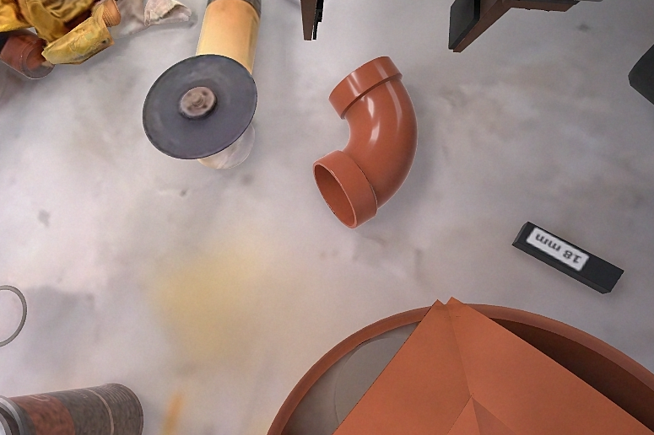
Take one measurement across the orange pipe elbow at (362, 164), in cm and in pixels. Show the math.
Physical span ~ 15.8 cm
Endpoints: (348, 227), (388, 56)
Span in pixels = sqrt((388 - 348)**2 + (227 - 56)**2) = 176 px
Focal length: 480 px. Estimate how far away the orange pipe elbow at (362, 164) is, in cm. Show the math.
Distance = focal length * physical span / span in pixels = 480 * 15.8 / 176 = 43.1 cm
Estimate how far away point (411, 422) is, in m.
0.102
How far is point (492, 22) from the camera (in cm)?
22.8
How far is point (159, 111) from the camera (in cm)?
42.2
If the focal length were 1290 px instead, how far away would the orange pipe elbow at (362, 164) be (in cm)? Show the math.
Distance = focal length * physical span / span in pixels = 1290 * 15.8 / 176 = 115.8 cm
